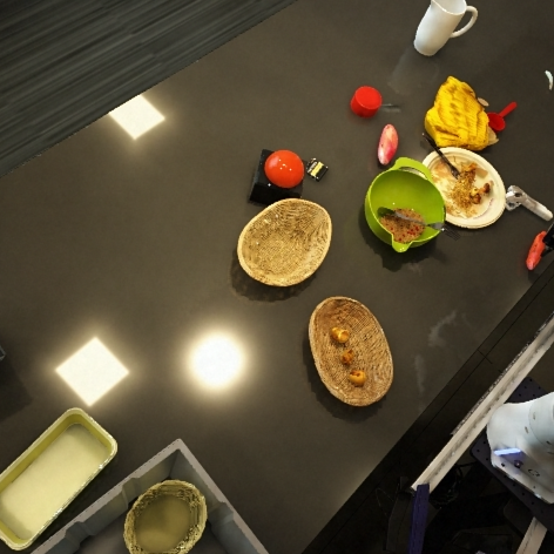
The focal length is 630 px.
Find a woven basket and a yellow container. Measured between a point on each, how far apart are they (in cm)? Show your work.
Woven basket: at (247, 256), depth ≈ 128.3 cm
Yellow container: at (67, 441), depth ≈ 111.6 cm
Offset across the image ≈ 46.1 cm
Depth offset = 128.3 − 111.6 = 16.7 cm
Straight-line distance = √(offset across the image² + depth offset²) = √(46.1² + 16.7²) = 49.0 cm
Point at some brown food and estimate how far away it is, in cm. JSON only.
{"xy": [466, 197], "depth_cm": 151.7}
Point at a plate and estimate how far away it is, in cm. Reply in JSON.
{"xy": [490, 214], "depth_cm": 151.7}
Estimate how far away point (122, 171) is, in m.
1.360
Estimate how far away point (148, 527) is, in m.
1.084
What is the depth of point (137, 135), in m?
1.405
